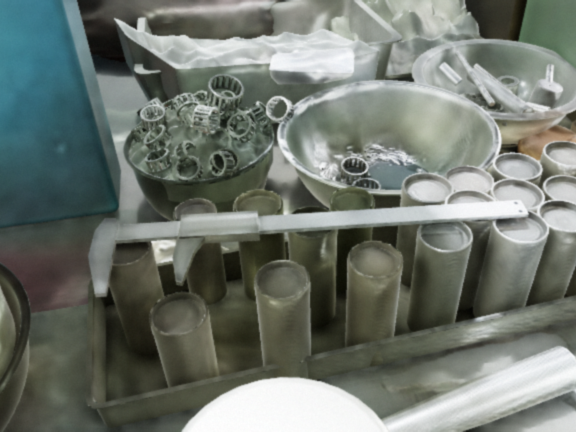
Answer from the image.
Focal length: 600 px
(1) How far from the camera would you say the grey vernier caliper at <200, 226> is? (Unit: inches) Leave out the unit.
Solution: 16.7
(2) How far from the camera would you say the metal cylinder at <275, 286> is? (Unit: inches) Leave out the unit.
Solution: 15.4
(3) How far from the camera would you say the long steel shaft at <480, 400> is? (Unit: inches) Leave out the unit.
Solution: 15.7
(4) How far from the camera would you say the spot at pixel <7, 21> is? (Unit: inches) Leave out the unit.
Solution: 19.5
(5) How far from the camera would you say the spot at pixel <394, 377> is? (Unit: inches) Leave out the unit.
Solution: 17.6
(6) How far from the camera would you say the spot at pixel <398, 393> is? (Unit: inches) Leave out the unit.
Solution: 17.2
